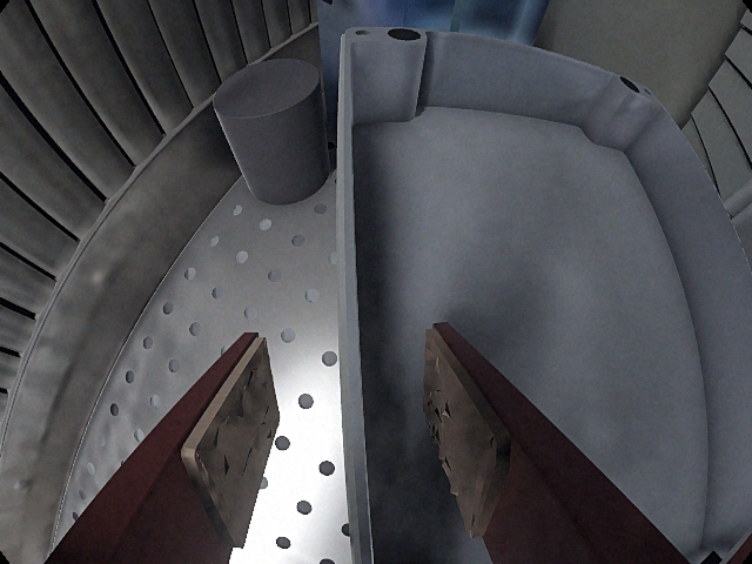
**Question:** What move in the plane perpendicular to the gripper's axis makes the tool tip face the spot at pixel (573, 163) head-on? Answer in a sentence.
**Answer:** Adjust 0.106 metres right and 0.065 metres up.

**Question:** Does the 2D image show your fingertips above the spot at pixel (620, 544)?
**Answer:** Yes.

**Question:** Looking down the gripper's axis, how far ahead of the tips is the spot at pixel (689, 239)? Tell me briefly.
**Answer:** 0.023 metres or so.

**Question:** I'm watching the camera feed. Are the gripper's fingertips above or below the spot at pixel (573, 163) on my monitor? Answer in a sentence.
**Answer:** In the shot, the gripper's fingertips are below the spot at pixel (573, 163).

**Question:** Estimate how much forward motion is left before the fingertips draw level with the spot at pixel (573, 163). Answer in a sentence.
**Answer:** That'd be 0.061 metres.

